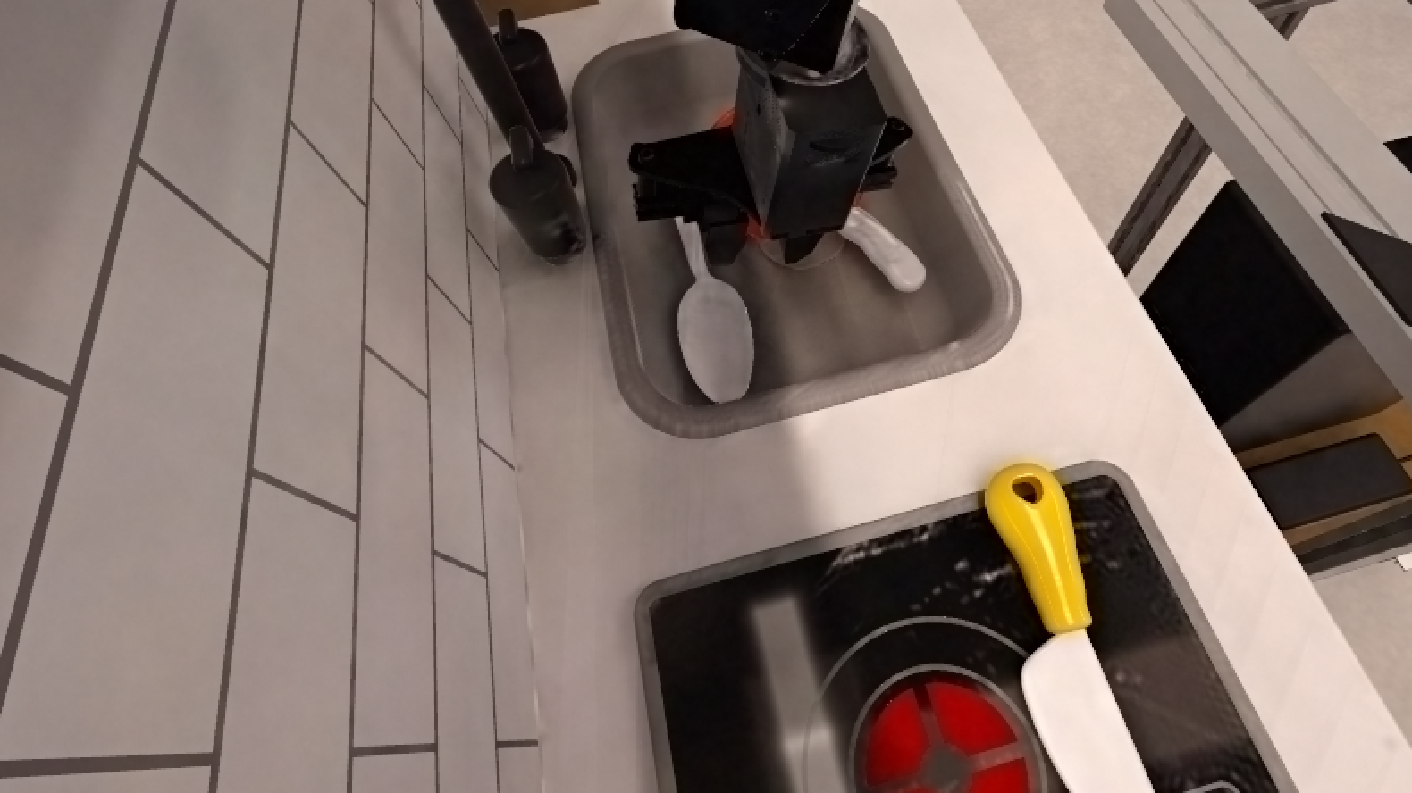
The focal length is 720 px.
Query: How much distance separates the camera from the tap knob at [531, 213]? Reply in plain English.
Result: It's 0.30 m away.
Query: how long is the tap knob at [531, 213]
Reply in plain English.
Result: Approximately 0.05 m.
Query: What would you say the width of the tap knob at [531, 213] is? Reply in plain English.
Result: My estimate is 0.03 m.
